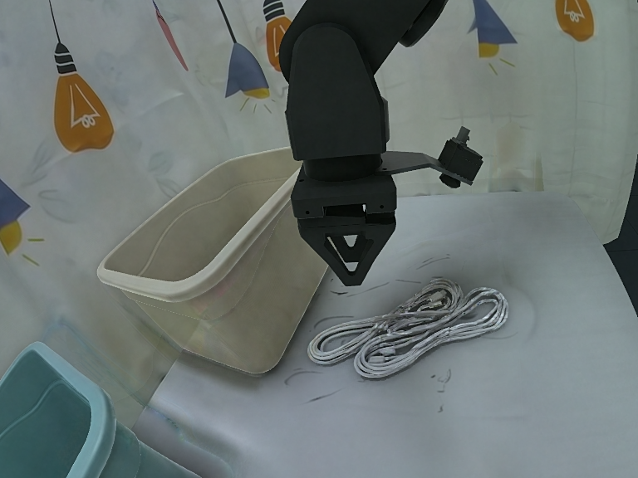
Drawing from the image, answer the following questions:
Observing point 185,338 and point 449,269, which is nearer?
point 185,338

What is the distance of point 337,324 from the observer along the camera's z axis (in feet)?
1.144

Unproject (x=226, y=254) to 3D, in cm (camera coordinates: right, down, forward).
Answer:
(-7.3, 1.2, 22.4)

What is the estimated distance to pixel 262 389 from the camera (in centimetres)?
29.6

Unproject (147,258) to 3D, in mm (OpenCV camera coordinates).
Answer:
(-235, 27, 358)

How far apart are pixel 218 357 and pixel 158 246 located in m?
0.177

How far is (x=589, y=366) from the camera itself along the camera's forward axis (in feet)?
0.617

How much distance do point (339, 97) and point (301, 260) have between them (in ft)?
0.767

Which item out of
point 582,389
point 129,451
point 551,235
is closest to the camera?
point 129,451

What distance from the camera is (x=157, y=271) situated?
0.367 m

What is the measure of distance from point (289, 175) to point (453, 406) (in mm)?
392

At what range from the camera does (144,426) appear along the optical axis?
27.3 centimetres

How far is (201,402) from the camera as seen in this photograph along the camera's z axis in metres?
0.294

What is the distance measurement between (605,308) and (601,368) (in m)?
0.086

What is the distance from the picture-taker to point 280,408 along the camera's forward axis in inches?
10.67

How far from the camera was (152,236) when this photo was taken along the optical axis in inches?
14.46

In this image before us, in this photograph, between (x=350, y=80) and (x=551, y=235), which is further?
(x=551, y=235)

